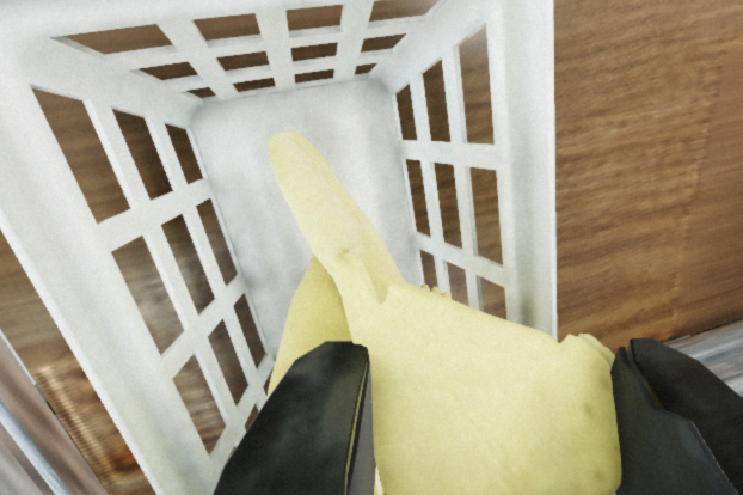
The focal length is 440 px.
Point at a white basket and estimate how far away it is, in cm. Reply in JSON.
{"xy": [143, 403], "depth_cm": 9.6}
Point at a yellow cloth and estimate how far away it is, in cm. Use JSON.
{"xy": [459, 440], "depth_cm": 7.1}
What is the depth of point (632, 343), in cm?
7.5
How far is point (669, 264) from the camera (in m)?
0.20
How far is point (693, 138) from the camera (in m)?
0.18
